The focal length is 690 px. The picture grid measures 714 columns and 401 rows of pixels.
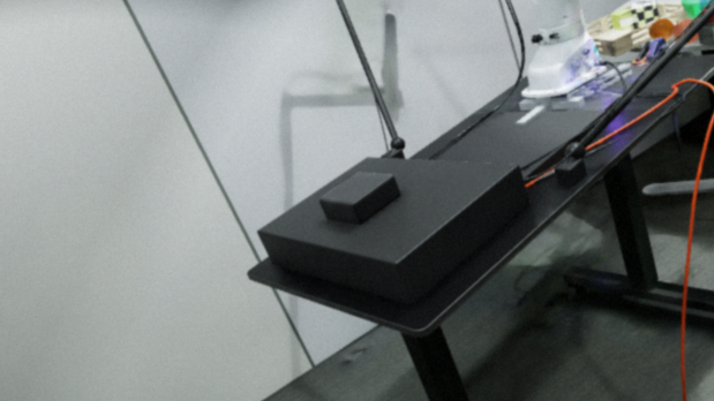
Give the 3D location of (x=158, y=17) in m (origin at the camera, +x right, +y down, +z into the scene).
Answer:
(-0.593, -0.547, 2.100)

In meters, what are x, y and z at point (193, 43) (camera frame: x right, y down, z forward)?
(-0.504, -0.485, 2.156)

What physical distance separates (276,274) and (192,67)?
93.9 centimetres

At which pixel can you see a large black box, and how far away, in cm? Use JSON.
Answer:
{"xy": [399, 250], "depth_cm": 118.5}

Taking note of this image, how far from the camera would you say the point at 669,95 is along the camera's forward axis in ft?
5.111

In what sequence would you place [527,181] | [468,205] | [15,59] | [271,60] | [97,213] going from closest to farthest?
[468,205] → [527,181] → [15,59] → [97,213] → [271,60]

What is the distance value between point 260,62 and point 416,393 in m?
1.190

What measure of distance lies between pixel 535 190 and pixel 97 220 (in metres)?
1.376

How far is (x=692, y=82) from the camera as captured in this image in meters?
1.577

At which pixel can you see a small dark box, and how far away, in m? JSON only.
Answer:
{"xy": [365, 198], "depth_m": 1.339}

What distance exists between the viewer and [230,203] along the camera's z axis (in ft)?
7.572

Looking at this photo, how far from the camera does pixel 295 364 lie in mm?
2532

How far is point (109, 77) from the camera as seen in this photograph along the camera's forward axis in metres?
2.073

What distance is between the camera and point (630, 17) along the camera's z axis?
223.5cm

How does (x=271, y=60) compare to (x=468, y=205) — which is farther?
(x=271, y=60)

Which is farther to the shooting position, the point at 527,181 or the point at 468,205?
the point at 527,181

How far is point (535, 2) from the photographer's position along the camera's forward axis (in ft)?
5.624

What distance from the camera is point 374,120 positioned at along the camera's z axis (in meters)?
2.474

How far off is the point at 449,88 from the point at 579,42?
2.952ft
